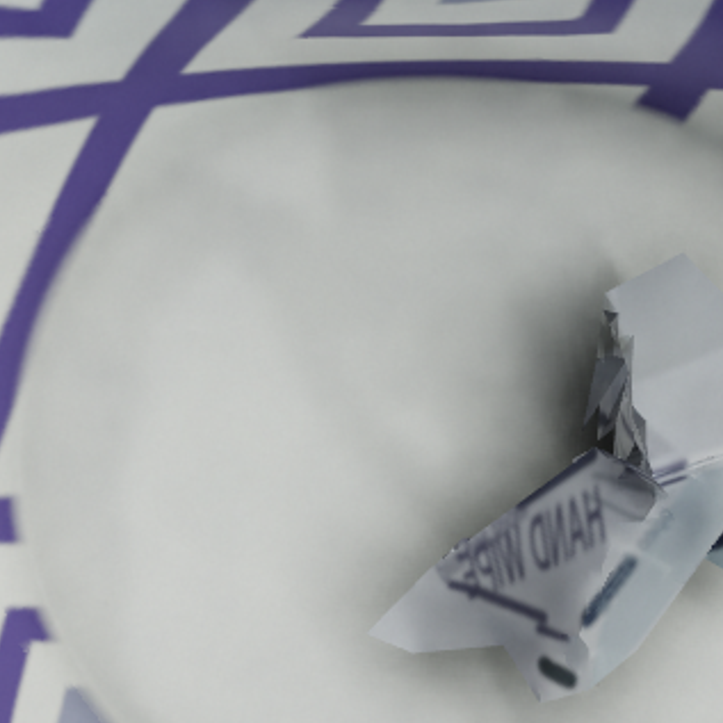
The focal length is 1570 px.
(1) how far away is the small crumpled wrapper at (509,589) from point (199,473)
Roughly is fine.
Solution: 0.04 metres
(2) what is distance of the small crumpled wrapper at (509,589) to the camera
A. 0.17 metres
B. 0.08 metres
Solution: A
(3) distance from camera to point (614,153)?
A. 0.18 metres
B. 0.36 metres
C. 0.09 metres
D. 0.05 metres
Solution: A
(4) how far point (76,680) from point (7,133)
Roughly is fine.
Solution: 0.06 metres
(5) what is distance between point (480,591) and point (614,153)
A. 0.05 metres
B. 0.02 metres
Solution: A
